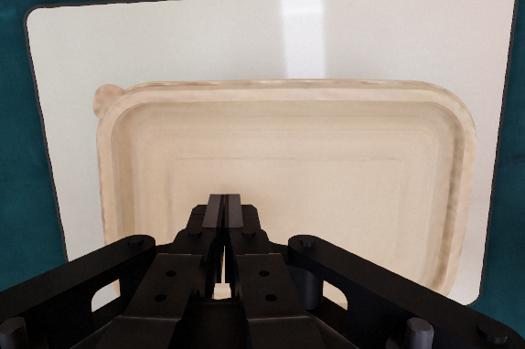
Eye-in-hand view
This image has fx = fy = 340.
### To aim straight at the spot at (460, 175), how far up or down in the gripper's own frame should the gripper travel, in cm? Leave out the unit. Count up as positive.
1.7

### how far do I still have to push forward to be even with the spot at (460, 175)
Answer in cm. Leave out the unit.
1.2

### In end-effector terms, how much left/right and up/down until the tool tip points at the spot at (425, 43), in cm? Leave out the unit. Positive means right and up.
12.1, 8.1

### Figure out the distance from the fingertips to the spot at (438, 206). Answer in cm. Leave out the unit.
10.6

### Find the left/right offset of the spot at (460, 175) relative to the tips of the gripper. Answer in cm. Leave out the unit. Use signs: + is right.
10.9

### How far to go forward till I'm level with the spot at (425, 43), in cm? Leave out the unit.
7.7

